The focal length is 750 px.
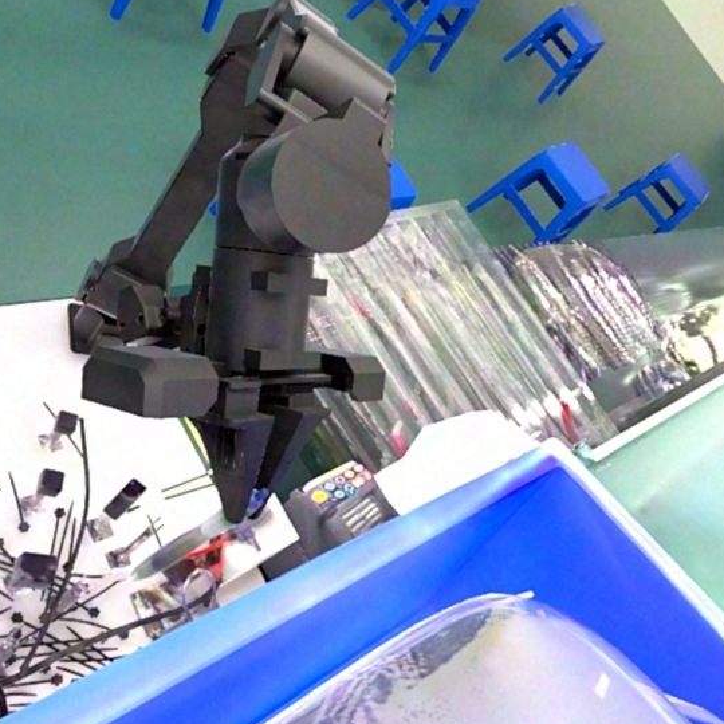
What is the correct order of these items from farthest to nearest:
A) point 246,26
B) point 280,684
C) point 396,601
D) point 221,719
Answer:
point 246,26 > point 396,601 > point 280,684 > point 221,719

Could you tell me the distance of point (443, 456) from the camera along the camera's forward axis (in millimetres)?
602

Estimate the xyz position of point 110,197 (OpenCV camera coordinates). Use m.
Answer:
(-0.688, -0.448, 2.058)

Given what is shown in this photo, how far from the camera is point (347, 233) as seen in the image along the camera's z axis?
33.2cm

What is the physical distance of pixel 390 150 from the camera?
0.418 metres

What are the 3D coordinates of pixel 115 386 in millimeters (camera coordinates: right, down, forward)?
(-116, 12, 352)

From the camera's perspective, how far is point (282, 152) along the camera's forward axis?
1.035 ft

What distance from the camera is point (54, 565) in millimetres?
636

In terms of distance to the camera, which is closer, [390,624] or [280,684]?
[280,684]

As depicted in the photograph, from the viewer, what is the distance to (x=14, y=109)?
6.606ft

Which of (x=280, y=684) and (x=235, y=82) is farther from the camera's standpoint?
(x=235, y=82)

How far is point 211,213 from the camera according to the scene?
227.2 cm

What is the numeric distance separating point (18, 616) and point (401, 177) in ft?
5.925

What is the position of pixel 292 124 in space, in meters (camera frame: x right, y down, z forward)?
(-0.034, -0.116, 0.371)

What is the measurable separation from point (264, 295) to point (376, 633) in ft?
0.662

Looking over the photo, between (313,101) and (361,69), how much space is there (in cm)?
3.2

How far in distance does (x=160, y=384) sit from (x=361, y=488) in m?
0.521

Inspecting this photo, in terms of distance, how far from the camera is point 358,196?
331 millimetres

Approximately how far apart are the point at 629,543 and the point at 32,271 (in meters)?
1.710

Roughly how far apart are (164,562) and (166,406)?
17.1cm

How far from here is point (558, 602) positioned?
40.6 centimetres

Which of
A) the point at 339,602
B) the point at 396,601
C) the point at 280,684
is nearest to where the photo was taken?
the point at 339,602

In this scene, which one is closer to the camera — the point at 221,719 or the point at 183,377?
the point at 221,719
